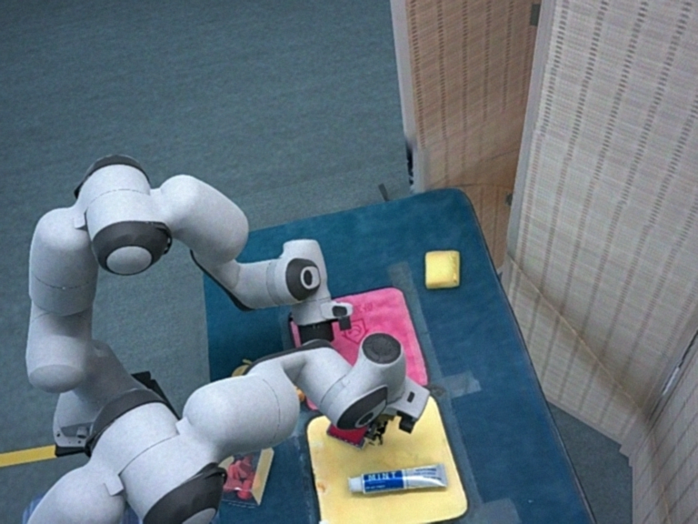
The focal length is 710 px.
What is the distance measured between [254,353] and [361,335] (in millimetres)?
257

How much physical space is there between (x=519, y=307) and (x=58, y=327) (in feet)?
4.10

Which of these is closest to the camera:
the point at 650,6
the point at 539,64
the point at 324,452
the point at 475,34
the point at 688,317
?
the point at 650,6

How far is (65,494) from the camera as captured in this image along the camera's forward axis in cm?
88.4

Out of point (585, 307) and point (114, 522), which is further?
point (585, 307)

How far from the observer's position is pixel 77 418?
150.7 centimetres

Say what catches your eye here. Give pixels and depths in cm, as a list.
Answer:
- yellow sponge (440, 268): 173.1 cm
- toothpaste tube (383, 478): 141.0 cm

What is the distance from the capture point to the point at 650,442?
1943 millimetres

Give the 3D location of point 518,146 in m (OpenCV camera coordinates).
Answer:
(0.513, -0.351, 2.147)

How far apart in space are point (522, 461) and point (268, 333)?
64.8 centimetres

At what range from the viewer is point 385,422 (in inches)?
55.70

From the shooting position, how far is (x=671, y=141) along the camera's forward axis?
4.318ft

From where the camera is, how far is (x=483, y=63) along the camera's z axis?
1801mm

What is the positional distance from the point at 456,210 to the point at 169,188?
3.067ft

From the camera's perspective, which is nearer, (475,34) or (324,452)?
(324,452)

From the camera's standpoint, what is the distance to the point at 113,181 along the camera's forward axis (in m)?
1.13

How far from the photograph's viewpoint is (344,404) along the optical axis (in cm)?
120.6

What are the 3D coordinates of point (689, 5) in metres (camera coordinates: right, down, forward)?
(0.540, -0.407, 1.125)
